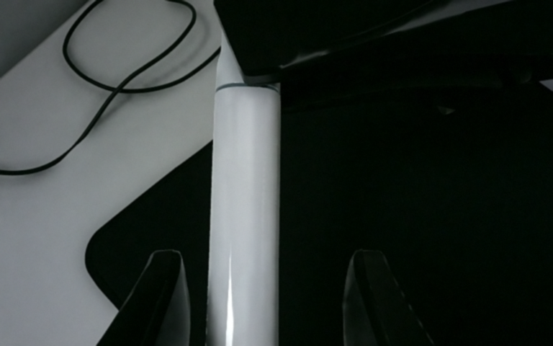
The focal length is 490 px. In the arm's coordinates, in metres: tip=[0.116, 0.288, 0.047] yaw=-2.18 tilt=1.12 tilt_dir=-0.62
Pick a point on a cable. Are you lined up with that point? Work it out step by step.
Cable: at (61, 157)
Where the gripper would land if lowered vertically: (267, 291)
Error right in the picture ≈ -0.120 m
Error up in the picture ≈ 0.109 m
Picture right, in the arm's axes = (cos(yaw), sin(yaw)) = (cos(-2.18), sin(-2.18)) = (-0.572, -0.820)
Picture up, in the arm's axes = (-sin(yaw), cos(yaw)) = (0.820, -0.572)
Move = error right × picture right + error up × picture up = -0.120 × (-0.572, -0.820) + 0.109 × (0.820, -0.572) = (0.158, 0.036) m
Goal = tip + move = (0.116, 0.288) + (0.158, 0.036) = (0.274, 0.324) m
Distance to move = √(0.158² + 0.036²) = 0.162 m
Lined up (within 0.02 m)? 0.162 ≥ 0.02, so no
